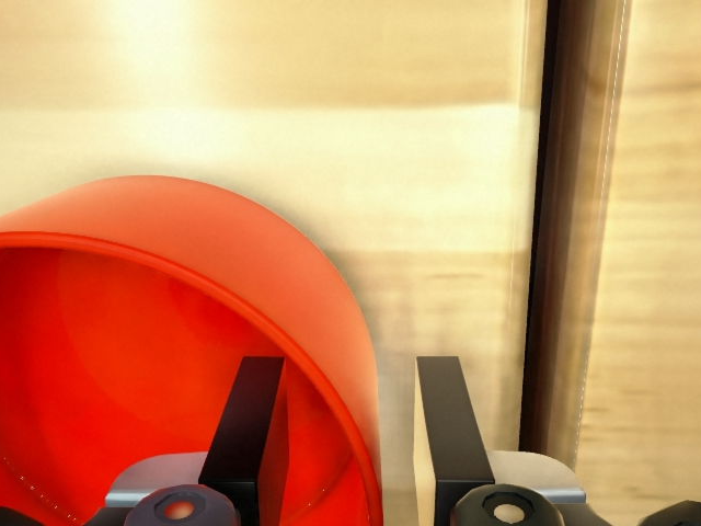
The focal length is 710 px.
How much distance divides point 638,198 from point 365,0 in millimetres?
61

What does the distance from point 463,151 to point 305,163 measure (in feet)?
0.096

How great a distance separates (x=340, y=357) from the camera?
4.07 inches

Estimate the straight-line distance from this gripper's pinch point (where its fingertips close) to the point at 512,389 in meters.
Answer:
0.039

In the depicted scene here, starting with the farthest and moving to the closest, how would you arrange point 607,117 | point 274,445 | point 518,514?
point 607,117 > point 274,445 > point 518,514

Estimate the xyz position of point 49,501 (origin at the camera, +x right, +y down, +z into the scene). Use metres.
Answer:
(-0.064, 0.051, 0.155)

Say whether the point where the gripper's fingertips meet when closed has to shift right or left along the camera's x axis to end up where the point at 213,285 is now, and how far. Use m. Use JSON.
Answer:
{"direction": "left", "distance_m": 0.017}

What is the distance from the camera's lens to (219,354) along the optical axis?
142 mm

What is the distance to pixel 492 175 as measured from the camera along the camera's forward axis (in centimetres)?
13.2

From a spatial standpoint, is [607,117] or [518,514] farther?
[607,117]

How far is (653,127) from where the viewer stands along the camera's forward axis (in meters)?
0.127

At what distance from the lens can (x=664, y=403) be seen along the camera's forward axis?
143 millimetres

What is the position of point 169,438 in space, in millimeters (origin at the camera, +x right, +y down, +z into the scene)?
(-37, 36, 149)

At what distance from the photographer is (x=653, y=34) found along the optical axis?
4.81 inches

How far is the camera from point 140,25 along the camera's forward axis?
5.00 inches

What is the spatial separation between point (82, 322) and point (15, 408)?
0.025 meters

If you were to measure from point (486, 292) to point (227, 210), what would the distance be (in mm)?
53

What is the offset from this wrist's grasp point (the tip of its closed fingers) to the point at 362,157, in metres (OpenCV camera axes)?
(0.002, -0.045, 0.008)

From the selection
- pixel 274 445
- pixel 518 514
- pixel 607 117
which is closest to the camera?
pixel 518 514

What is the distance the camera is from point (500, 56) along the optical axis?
125 millimetres

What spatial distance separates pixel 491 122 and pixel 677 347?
58 mm

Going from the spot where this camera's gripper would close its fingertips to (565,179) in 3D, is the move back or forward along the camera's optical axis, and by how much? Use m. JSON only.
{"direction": "forward", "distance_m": 0.019}

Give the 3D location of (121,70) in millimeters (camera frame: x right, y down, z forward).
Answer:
(-41, -35, 129)

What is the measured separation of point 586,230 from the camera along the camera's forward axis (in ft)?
0.441

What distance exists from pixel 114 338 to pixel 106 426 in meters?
0.020

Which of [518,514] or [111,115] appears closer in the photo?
[518,514]

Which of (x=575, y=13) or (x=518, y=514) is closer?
(x=518, y=514)
